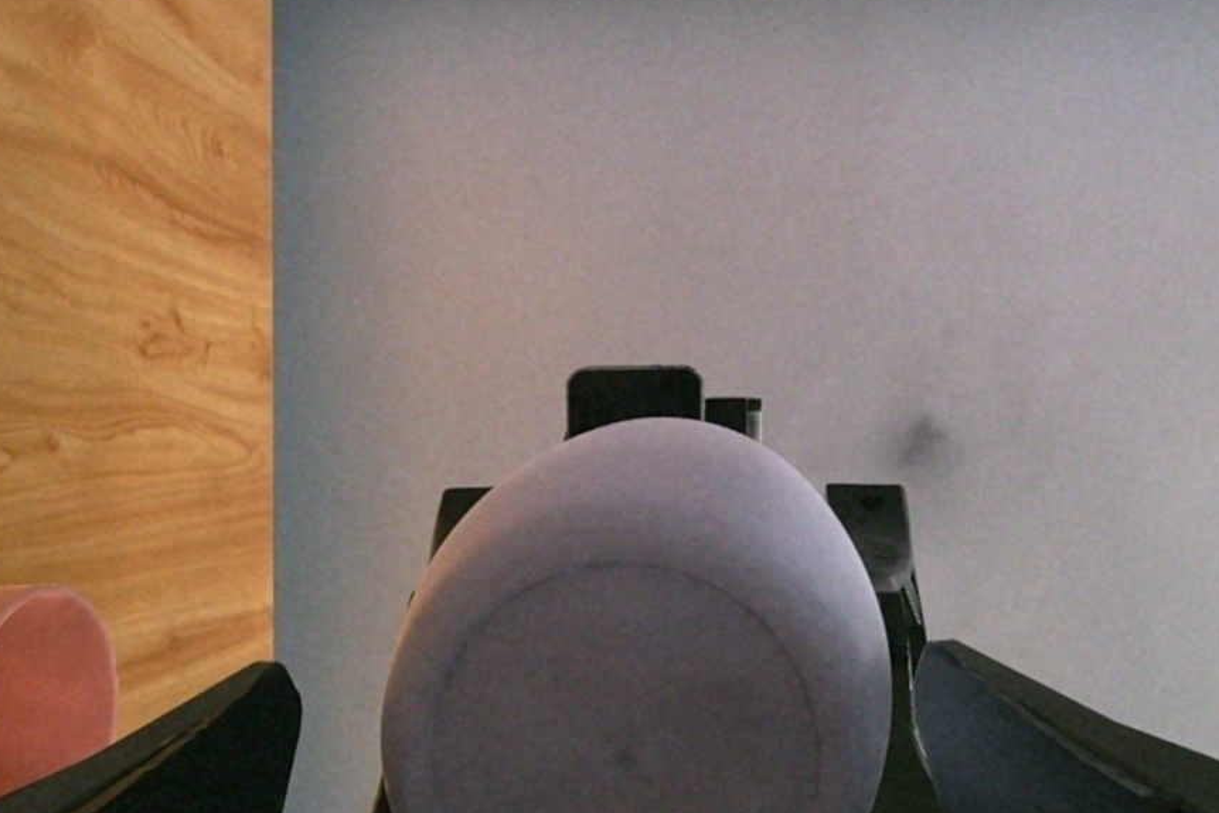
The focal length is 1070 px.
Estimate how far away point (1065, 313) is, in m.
0.770
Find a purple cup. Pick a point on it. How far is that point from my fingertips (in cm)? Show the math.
Where the fingertips would meet: pixel (600, 643), depth ≈ 14.1 cm
Purple cup: pixel (620, 670), depth ≈ 11.2 cm
Ahead = object depth − fingertip depth = 11.2 − 14.1 = -2.9 cm
Right of the fingertips ≈ 0.2 cm
Down from the fingertips ≈ -0.1 cm
Distance = √(ahead² + right² + down²) = √((-2.9)² + 0.2² + (-0.1)²) = 2.9 cm
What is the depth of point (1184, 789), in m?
0.087
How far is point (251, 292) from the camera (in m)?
0.709
